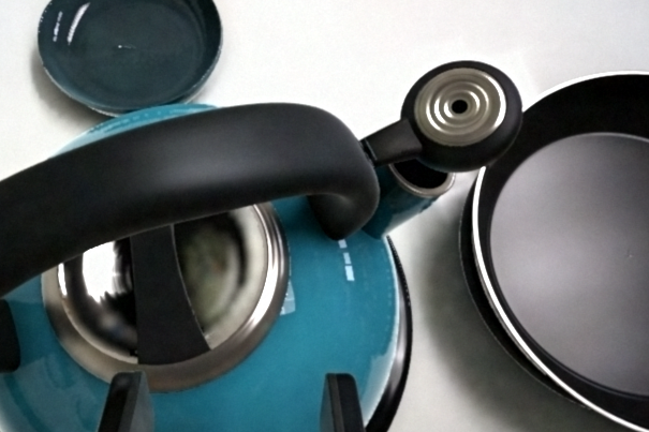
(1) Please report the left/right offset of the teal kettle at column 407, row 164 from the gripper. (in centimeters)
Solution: 7cm to the right
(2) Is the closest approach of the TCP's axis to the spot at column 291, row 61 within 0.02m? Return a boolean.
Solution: False
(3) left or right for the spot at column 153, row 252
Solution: Left
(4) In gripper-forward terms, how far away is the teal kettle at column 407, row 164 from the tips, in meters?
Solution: 0.11m
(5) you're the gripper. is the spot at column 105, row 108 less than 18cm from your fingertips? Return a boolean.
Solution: False
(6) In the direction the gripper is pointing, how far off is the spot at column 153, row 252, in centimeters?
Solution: 6cm
